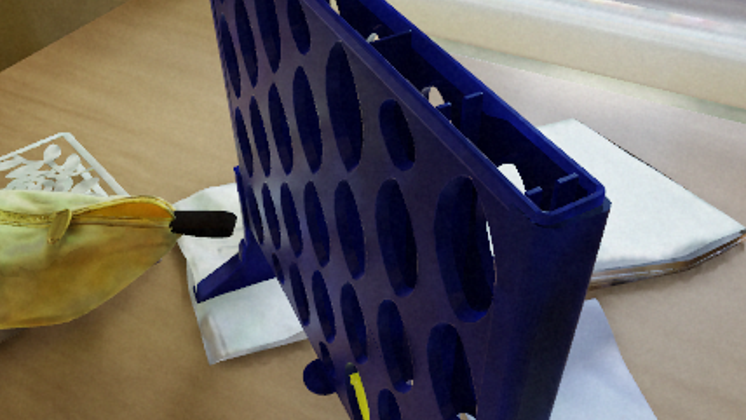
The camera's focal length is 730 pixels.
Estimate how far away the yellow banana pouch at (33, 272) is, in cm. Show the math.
Physical size ≈ 8.7 cm
Endpoints: (33, 189), (33, 325)
Size in the image = 325 − 189 = 136 px
Distance = focal length × physical size ÷ size in the image = 730 × 8.7 ÷ 136 = 46.7 cm
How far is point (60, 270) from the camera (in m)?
0.424
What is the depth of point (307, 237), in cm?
31.2
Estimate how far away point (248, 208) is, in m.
0.428
